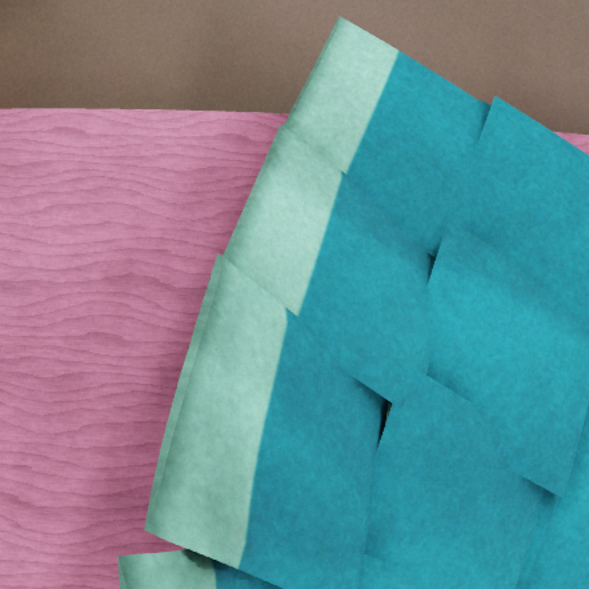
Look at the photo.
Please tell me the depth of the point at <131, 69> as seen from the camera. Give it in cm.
37.1cm

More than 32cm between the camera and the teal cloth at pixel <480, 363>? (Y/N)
N

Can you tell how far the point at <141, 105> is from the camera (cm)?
36.8cm

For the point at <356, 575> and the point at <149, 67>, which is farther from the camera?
the point at <149, 67>

